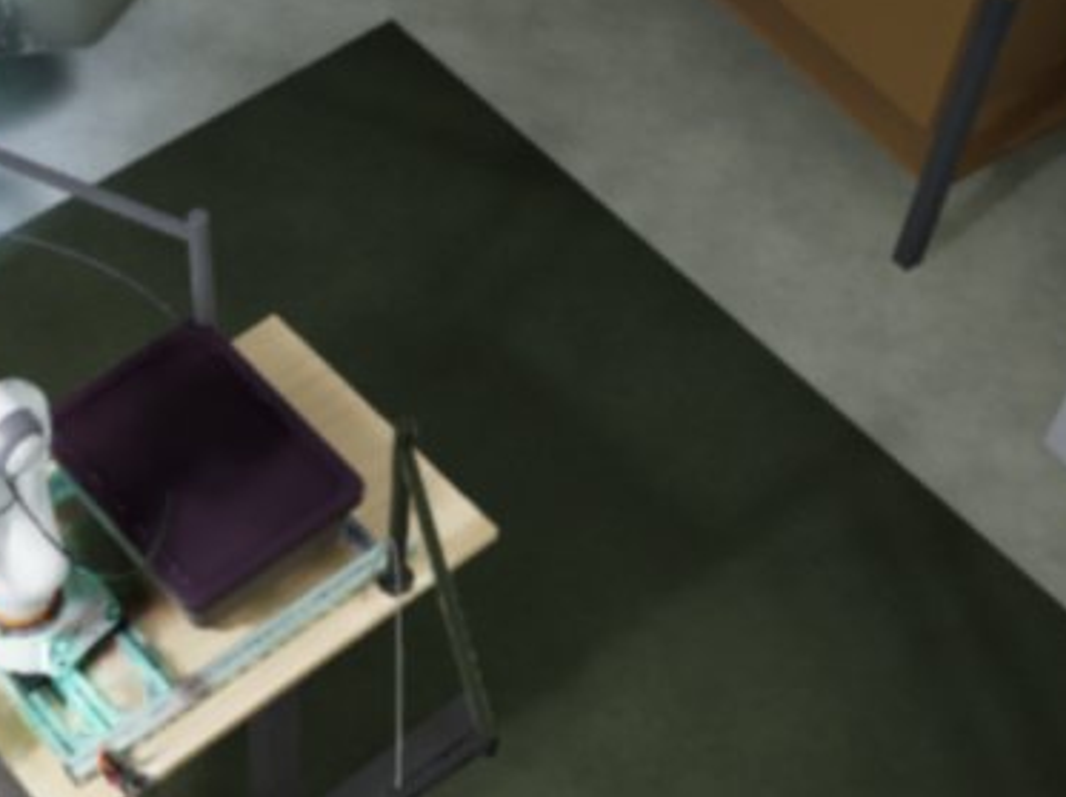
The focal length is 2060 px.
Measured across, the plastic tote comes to 1.6ft.
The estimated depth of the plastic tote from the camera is 11.1ft.
